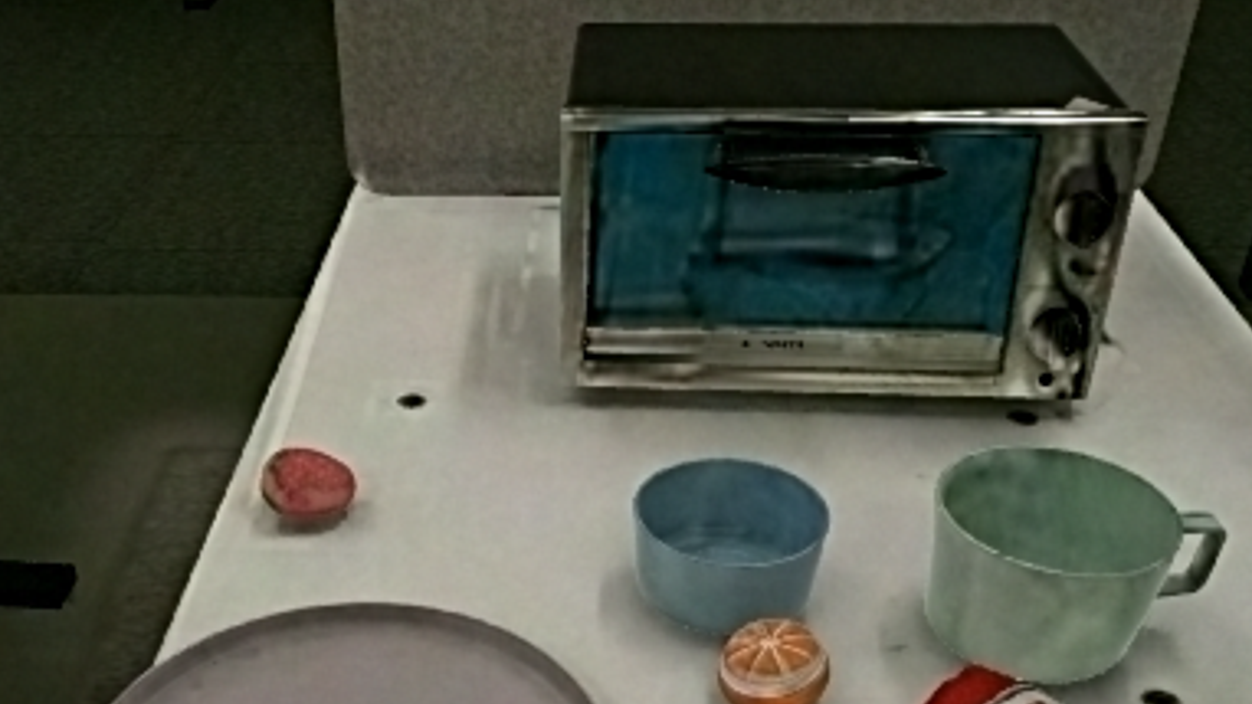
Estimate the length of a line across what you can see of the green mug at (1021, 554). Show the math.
Physical size ~ 11.7 cm
Opposite edges: (934, 522), (1153, 604)
Apparent size = sqrt((1153 - 934)**2 + (604 - 522)**2) = 234 px
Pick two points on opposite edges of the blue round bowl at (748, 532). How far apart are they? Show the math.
Physical size ~ 10.3 cm
Opposite edges: (636, 546), (821, 546)
Apparent size = 821 - 636 = 185 px
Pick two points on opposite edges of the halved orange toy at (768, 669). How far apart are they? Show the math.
Physical size ~ 5.7 cm
Opposite edges: (717, 669), (828, 669)
Apparent size = 828 - 717 = 111 px
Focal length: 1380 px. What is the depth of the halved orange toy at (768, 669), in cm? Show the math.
Distance = focal length * physical size / apparent size = 1380 * 5.7 / 111 = 70.9 cm
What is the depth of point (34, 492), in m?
2.006
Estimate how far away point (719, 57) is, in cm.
100.5
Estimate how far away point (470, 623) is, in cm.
78.8
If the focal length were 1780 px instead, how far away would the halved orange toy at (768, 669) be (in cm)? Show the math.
Distance = focal length * physical size / apparent size = 1780 * 5.7 / 111 = 91.4 cm
